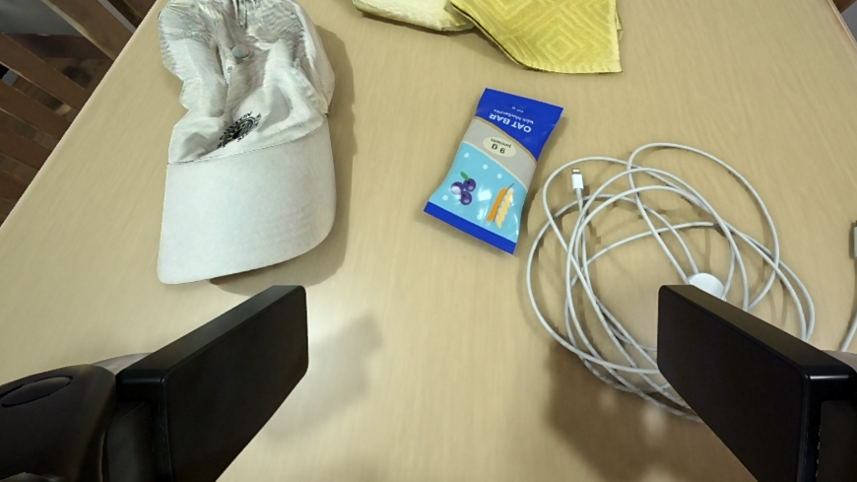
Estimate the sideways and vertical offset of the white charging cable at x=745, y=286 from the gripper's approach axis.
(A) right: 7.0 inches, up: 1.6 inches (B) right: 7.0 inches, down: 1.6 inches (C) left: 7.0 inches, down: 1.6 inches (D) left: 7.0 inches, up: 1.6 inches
(B) right: 7.0 inches, down: 1.6 inches
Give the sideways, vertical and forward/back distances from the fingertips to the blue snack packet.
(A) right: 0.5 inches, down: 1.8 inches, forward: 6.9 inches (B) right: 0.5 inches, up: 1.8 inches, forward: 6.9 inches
(B) right: 0.5 inches, up: 1.8 inches, forward: 6.9 inches
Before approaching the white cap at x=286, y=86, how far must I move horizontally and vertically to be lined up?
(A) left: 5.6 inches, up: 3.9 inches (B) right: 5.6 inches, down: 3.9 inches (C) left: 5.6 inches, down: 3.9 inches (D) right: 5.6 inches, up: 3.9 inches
(A) left: 5.6 inches, up: 3.9 inches
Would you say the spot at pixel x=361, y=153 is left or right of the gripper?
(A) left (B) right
(A) left
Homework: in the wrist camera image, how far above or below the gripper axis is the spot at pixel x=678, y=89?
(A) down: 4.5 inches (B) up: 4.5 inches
(B) up: 4.5 inches
